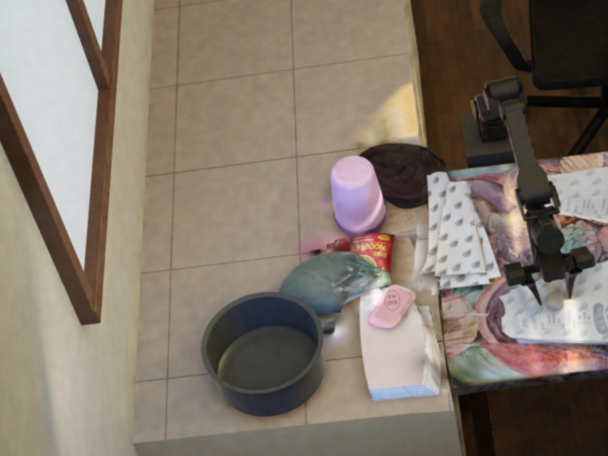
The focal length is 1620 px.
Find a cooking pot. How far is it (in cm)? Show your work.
Pixel: (256, 374)
Edge pixels: (259, 292), (265, 416)
Size in pixels = sqrt((265 - 259)^2 + (416 - 292)^2) = 124 px
Physical size ≈ 27.0 cm
Depth = focal length * physical size / size in pixels = 1620 * 27.0 / 124 = 352.7 cm
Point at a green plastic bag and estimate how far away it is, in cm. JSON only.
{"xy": [327, 275], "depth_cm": 351.8}
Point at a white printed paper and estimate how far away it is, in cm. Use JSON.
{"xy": [466, 250], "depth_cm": 356.5}
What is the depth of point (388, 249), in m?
3.59
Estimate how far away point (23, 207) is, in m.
2.82
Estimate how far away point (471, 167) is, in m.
3.81
